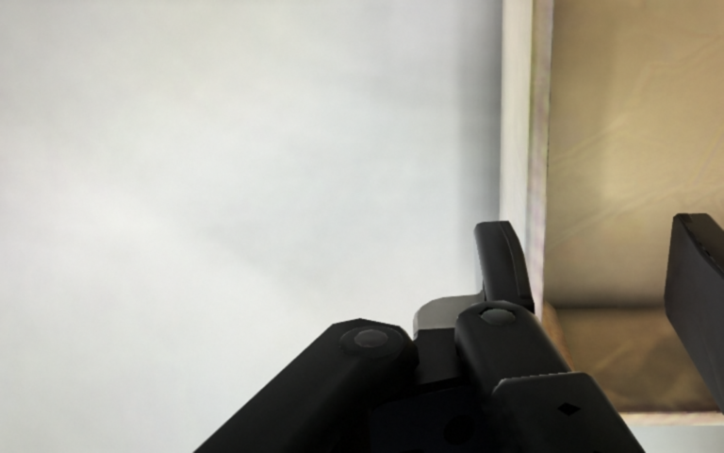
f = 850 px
[request] Compute the depth of the point at column 53, row 188 in camera coordinates.
(A) 47.3 centimetres
(B) 27.3 centimetres
(C) 82.0 centimetres
(D) 142.0 centimetres
[reply] B
[request] which is nearer, the point at column 592, row 293 or the point at column 403, row 369
(A) the point at column 592, row 293
(B) the point at column 403, row 369
[reply] B
[request] Judging from the image, how far is the point at column 592, row 293 from the point at column 142, row 194?
(A) 7.6 centimetres
(B) 2.0 centimetres
(C) 3.9 centimetres
(D) 14.7 centimetres
[reply] D
[request] Depth to the point at column 100, row 168, please.
(A) 16.7 centimetres
(B) 26.9 centimetres
[reply] B
[request] Camera-to-point at column 106, row 355 range?
(A) 16.0 centimetres
(B) 29.6 centimetres
[reply] B
[request] What distance separates the point at column 168, row 202 from the camera?
(A) 27.3 centimetres
(B) 121.1 centimetres
(C) 57.5 centimetres
[reply] A
[request] Work out how far the point at column 142, row 194 is from the camera's viewpoint.
(A) 27.2 centimetres
(B) 13.8 centimetres
[reply] A
